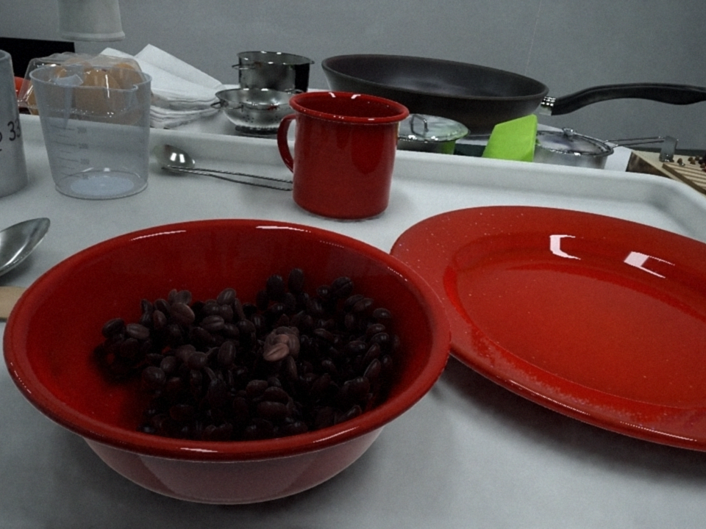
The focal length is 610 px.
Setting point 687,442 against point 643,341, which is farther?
point 643,341

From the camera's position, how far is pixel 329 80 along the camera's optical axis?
80.1 centimetres

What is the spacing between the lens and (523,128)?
0.64 meters

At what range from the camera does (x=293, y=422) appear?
0.725 feet

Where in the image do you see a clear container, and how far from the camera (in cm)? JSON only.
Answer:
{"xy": [77, 117], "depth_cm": 41.3}

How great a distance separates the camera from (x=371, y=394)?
23.6 centimetres

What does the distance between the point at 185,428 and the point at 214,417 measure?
1.2cm

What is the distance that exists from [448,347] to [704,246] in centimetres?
29.3

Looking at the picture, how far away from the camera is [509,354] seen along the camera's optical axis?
289 mm

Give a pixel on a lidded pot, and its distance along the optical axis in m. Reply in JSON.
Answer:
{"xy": [549, 139], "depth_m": 0.654}

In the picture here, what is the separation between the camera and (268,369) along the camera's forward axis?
23.9 centimetres

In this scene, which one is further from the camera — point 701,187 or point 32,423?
point 701,187

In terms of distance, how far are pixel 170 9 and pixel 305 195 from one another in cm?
91.3

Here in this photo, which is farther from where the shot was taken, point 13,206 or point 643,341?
point 13,206

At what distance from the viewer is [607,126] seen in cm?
150.4

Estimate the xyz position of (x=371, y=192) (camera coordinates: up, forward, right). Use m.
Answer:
(0.055, 0.455, 0.014)

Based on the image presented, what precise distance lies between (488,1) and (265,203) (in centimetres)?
104.4

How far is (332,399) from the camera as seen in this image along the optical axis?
0.25 m

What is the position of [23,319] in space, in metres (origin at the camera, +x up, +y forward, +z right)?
(-0.019, 0.213, -0.116)
